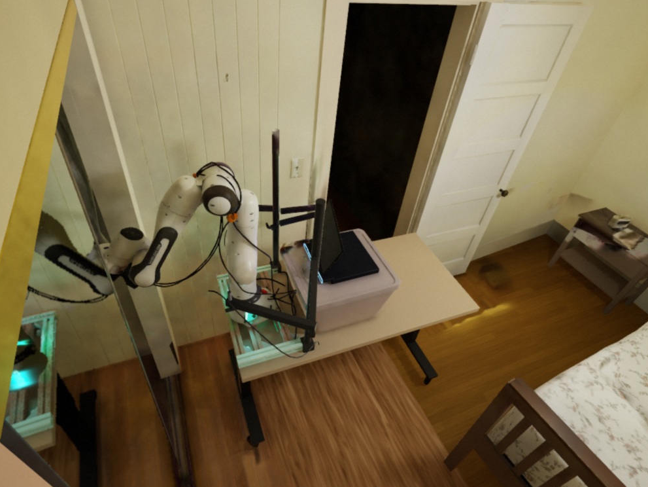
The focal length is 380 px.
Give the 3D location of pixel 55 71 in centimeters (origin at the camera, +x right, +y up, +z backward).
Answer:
(-45.5, 29.1, -63.8)

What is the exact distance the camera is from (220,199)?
1160mm

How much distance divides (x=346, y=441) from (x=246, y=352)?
101.5cm

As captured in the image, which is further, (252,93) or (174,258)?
(174,258)

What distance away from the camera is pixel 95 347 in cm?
67.3

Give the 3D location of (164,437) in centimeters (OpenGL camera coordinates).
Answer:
(-61.5, -74.6, -144.3)

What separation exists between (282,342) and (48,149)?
1.276 m

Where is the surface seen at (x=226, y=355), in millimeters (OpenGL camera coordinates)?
(-645, -737, -2484)

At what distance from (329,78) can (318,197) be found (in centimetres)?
64.4

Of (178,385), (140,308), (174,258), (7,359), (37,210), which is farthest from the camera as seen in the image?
(178,385)

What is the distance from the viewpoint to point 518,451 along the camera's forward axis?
1599mm

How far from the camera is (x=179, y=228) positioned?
4.102 ft

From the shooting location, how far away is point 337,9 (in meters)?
1.521

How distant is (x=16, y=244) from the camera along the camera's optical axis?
33.5 cm

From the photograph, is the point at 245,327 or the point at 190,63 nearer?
the point at 190,63

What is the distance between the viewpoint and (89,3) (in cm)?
121.9

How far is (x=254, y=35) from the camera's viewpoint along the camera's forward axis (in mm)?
1474

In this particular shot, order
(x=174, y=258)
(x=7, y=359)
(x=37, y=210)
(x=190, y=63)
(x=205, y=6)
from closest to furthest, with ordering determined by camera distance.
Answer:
(x=7, y=359) → (x=37, y=210) → (x=205, y=6) → (x=190, y=63) → (x=174, y=258)

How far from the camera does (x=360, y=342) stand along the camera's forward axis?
1.661 m

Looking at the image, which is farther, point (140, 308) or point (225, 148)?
point (140, 308)

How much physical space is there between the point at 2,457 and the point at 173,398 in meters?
2.242

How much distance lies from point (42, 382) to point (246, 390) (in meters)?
1.791

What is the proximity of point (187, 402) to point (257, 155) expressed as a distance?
1.508 metres
